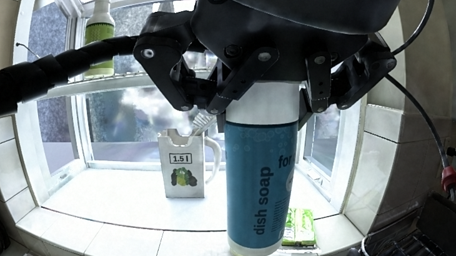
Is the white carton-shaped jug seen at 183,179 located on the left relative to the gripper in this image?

Yes.

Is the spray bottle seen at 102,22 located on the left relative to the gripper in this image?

Yes.

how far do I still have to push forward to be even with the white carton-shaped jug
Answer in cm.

The gripper's remaining advance to be level with the white carton-shaped jug is 33.0 centimetres.

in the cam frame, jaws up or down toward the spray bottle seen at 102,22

From the wrist cam's viewpoint, getting the tool on the spray bottle seen at 102,22 means going up.

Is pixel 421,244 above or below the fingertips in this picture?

Pixel 421,244 appears below the fingertips in the picture.

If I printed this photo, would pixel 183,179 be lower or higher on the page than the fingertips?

In the photo, pixel 183,179 appears lower than the fingertips.

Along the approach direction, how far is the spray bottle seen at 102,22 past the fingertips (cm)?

The approach-axis offset between the TCP and the spray bottle seen at 102,22 is 1.1 centimetres.

